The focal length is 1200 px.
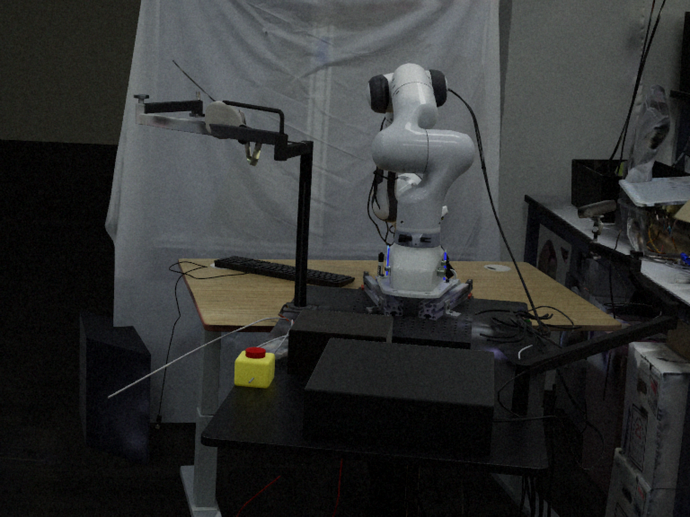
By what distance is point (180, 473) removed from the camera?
4.001 metres

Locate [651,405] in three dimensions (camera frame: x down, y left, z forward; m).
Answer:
(0.414, -0.865, 3.368)

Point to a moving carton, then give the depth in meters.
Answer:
(657, 384), 3.328 meters

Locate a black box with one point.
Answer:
(402, 411)

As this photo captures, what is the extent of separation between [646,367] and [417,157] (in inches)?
40.88

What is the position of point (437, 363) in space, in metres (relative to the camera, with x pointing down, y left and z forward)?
(0.200, -0.177, 2.269)

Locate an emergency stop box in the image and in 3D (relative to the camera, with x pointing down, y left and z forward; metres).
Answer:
(262, 376), at (0.232, 0.161, 2.343)

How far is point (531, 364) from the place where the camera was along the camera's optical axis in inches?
89.22

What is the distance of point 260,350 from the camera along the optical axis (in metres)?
2.361

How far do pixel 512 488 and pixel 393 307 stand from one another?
1.364m

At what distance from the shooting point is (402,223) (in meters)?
2.950

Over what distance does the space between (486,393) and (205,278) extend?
1703 mm

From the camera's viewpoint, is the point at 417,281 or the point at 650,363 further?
the point at 650,363

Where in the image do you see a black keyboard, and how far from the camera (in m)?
[290, 271], 3.738 m

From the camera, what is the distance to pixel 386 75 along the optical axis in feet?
10.406

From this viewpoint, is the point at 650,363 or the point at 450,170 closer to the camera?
the point at 450,170

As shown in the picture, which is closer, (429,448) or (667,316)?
(429,448)

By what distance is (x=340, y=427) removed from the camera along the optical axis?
2086 mm

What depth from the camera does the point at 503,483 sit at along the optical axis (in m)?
4.065

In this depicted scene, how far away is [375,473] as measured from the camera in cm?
233.0

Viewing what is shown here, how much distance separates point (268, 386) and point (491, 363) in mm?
440
